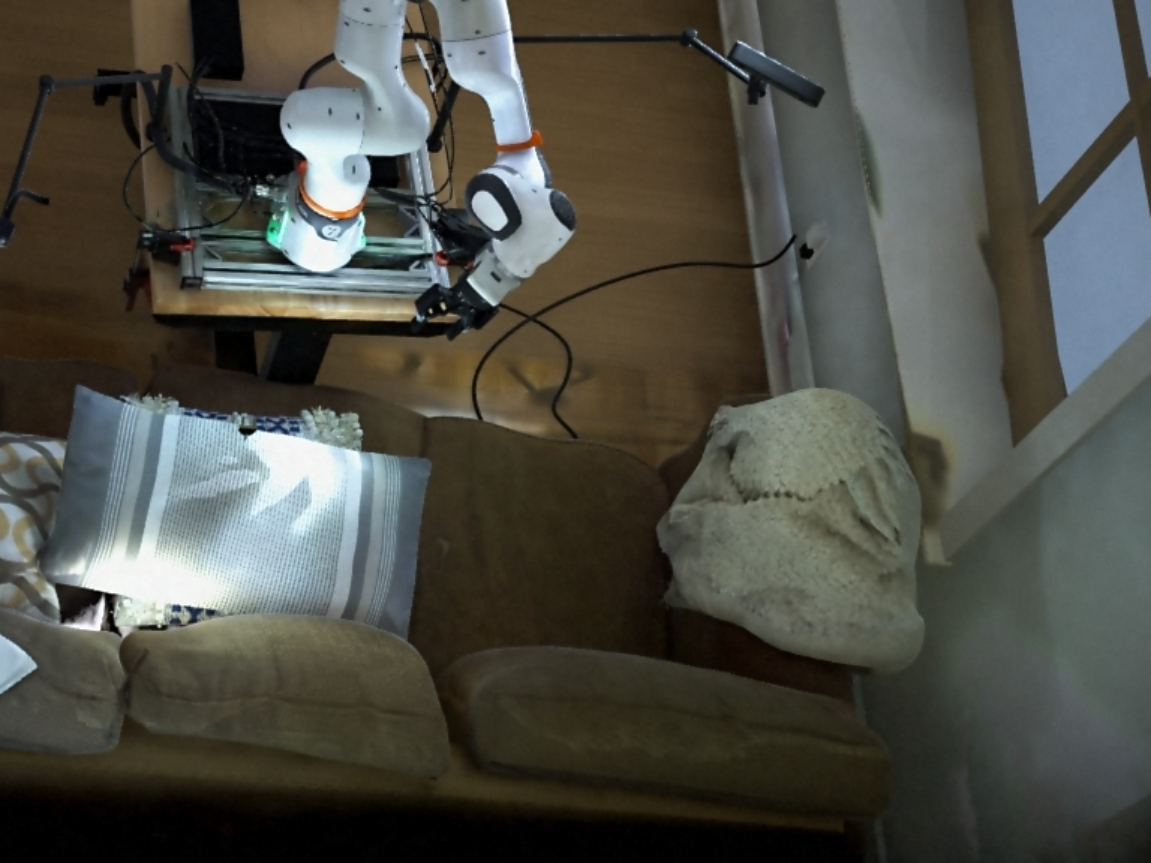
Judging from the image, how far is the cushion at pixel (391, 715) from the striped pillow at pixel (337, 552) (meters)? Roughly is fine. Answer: roughly 0.4 m
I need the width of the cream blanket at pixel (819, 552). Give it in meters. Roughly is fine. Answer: roughly 0.4 m
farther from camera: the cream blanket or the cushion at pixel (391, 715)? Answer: the cream blanket
